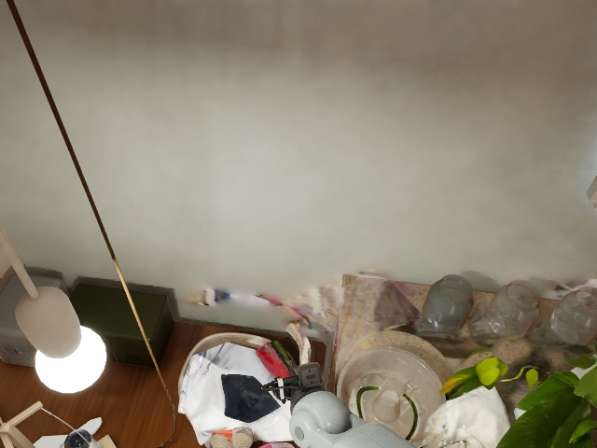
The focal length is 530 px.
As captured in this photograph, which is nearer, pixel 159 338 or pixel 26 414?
pixel 26 414

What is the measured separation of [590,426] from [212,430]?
76.2 cm

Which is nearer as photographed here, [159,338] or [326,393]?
[326,393]

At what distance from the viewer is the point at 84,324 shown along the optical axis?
1.27 m

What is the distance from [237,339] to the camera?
134.8cm

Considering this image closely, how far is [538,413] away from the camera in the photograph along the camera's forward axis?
3.406 feet

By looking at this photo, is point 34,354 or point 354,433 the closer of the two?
point 354,433

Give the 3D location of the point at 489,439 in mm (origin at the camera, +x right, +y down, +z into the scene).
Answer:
(384, 433, 1066)

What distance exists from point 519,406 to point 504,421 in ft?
0.17

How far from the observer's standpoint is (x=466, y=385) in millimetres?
1100

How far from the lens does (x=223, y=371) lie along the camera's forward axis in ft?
4.11

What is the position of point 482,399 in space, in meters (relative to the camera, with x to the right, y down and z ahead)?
(0.387, 0.370, 1.113)

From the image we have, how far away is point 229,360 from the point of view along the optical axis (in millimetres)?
1274

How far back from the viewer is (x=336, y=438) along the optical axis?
31.78 inches

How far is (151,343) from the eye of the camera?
49.69 inches

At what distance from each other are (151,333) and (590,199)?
1.00 m

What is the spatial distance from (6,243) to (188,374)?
967mm
